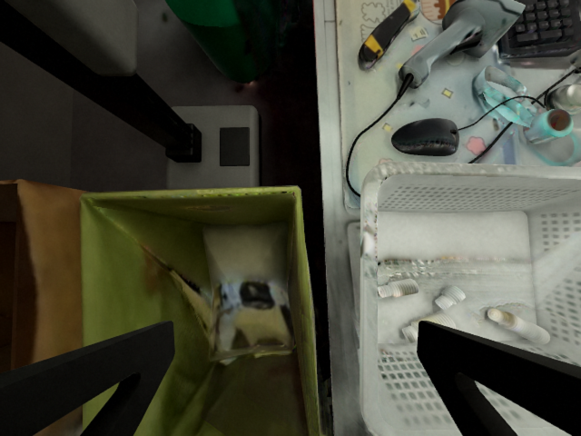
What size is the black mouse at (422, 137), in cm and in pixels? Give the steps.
True size: about 11.4 cm
Opposite edges: (392, 137), (459, 137)
Size in pixels = 459 - 392 = 67 px
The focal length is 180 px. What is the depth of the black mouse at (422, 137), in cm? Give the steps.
Distance = focal length * true size / size in pixels = 180 * 11.4 / 67 = 30.6 cm
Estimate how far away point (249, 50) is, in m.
0.885
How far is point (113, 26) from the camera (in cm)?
32.9
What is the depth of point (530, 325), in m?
0.279
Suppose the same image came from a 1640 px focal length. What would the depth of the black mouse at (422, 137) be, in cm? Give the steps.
Distance = focal length * true size / size in pixels = 1640 * 11.4 / 67 = 279.0 cm
